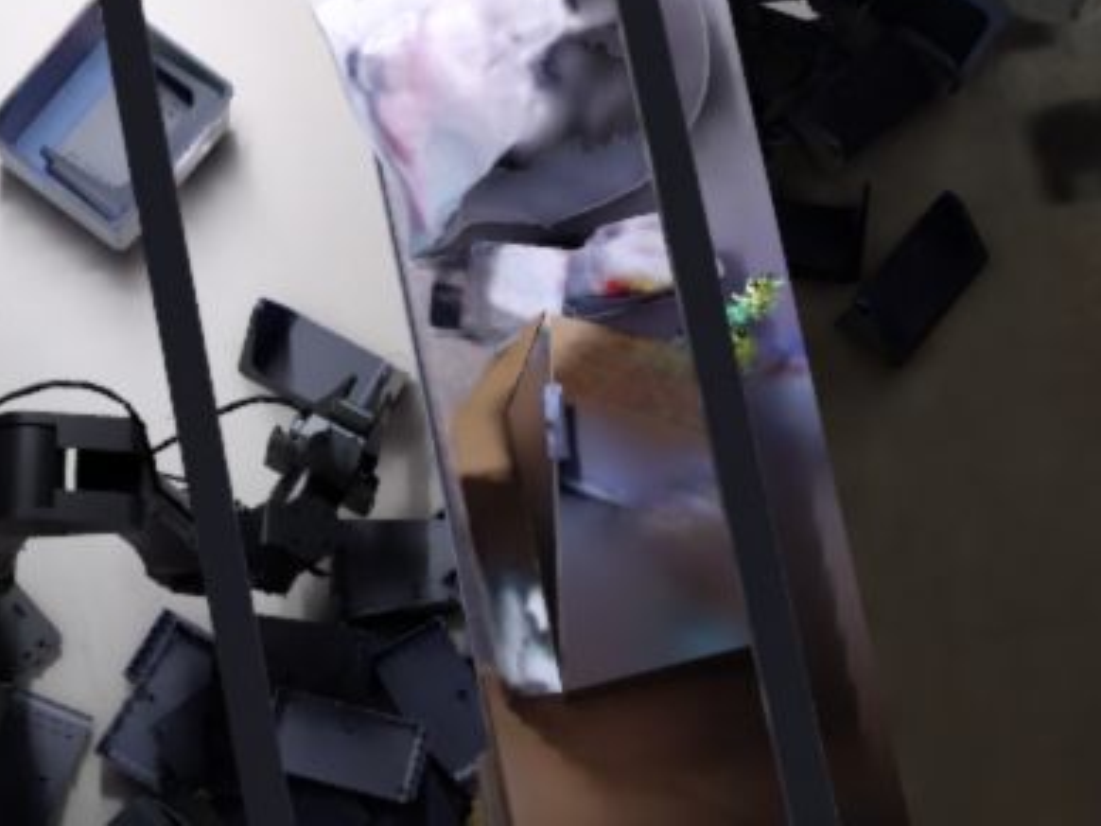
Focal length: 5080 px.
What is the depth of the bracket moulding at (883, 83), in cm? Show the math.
Physical size ≈ 14.3 cm
Opposite edges: (806, 141), (934, 45)
Size in pixels = √((934 − 806)² + (141 − 45)²) = 160 px
Depth = focal length × physical size / size in pixels = 5080 × 14.3 / 160 = 454.0 cm
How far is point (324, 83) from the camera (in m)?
4.61
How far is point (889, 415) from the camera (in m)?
4.52
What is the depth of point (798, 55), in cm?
461.8
